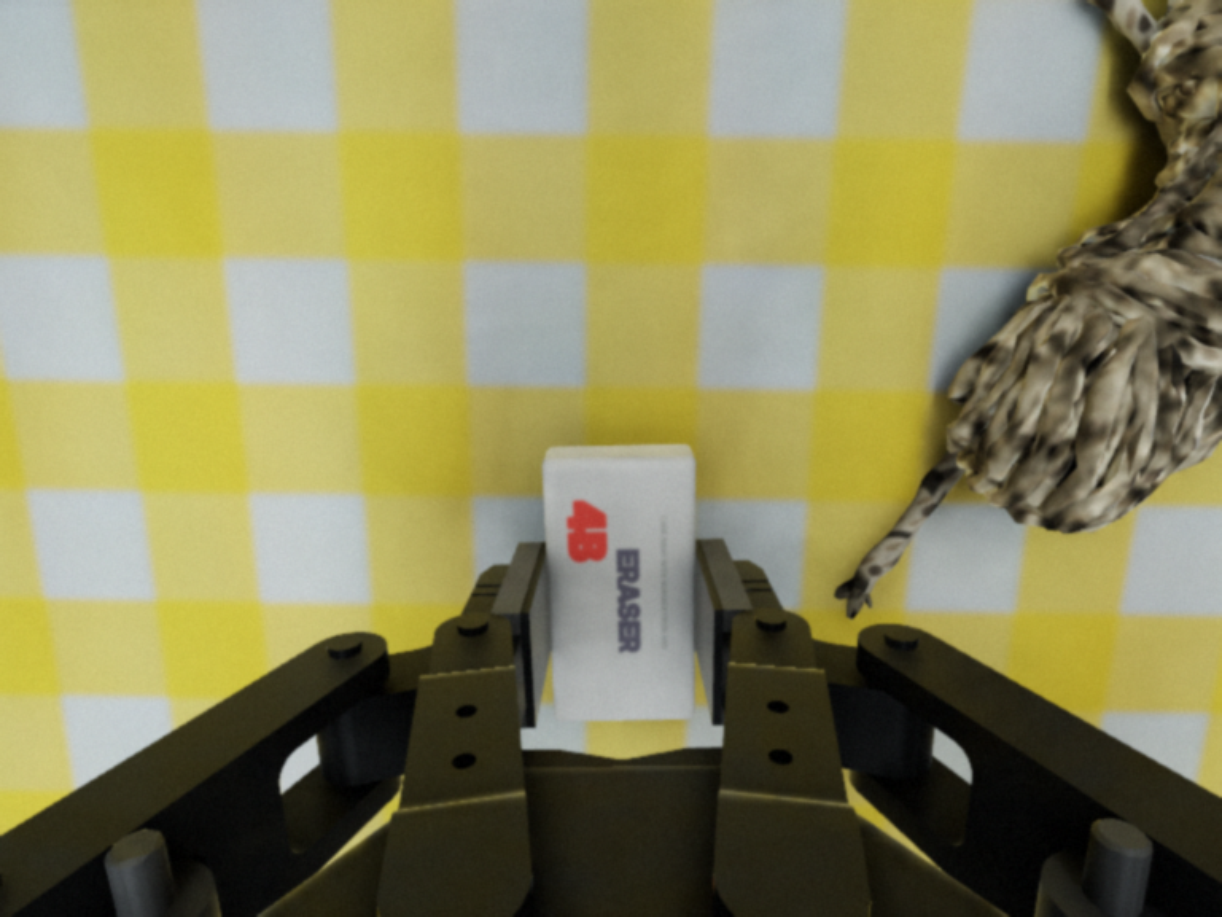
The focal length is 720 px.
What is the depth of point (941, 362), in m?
0.169
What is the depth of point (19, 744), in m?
0.192
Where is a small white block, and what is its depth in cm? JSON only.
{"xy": [626, 561], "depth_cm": 14.7}
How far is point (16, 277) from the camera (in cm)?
16.6
